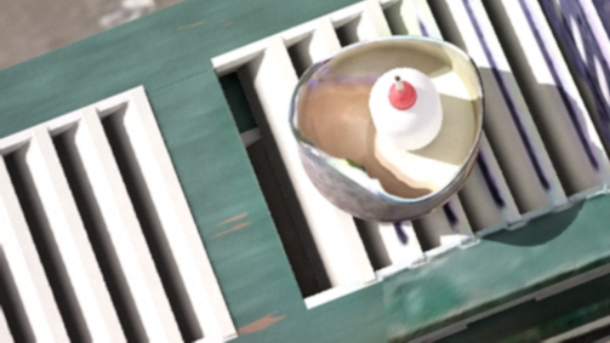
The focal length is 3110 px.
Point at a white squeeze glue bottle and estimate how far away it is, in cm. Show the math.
Pixel: (402, 132)
Edges: (373, 119), (438, 98)
Span in the image = sqrt((438 - 373)^2 + (119 - 98)^2) = 68 px
Actual span ≈ 5.4 cm
Depth = focal length * actual span / span in the image = 3110 * 5.4 / 68 = 247.0 cm
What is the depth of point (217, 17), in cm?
256.2
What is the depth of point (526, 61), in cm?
256.3
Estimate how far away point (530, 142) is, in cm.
253.2
